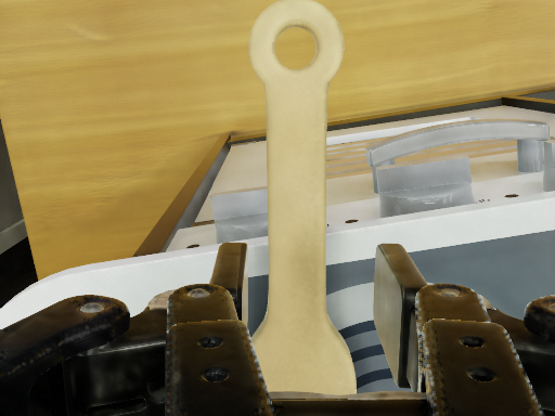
**Question:** How far into the scene is pixel (155, 86), counting from the camera in centimetres?
**Answer:** Close to 68 cm.

**Question:** How far into the scene is pixel (278, 287), counting from the camera in centimetres?
**Answer:** I'd estimate 19 cm.

**Question:** I need to know: is pixel (87, 360) over 5 cm from the camera? Reply YES or NO.
**Answer:** YES.

**Question:** What's the spatial distance between pixel (240, 262) and the wooden utensil located at (309, 352) in centimetres?
**Answer:** About 7 cm, straight-line.

**Question:** depth from camera for pixel (240, 262)
(in centimetres)
**Answer:** Pixel (240, 262) sits about 14 cm away.

**Question:** Distance of the wooden utensil located at (309, 352) from the lens in centimetres?
**Answer:** Approximately 20 cm.

